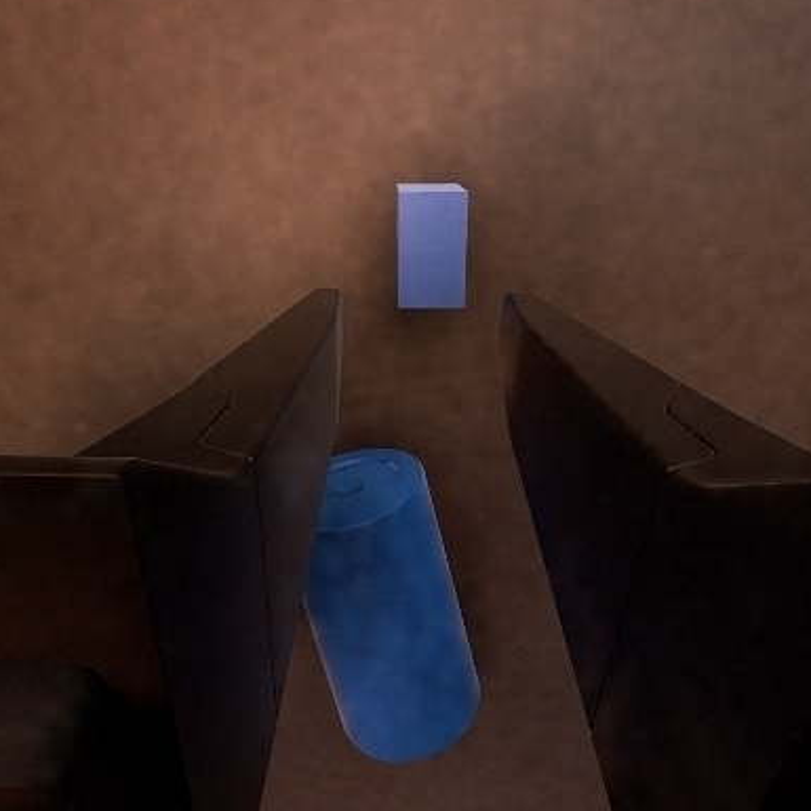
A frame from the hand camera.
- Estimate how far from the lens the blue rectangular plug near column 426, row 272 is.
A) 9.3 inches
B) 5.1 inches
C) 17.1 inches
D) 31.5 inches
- B)
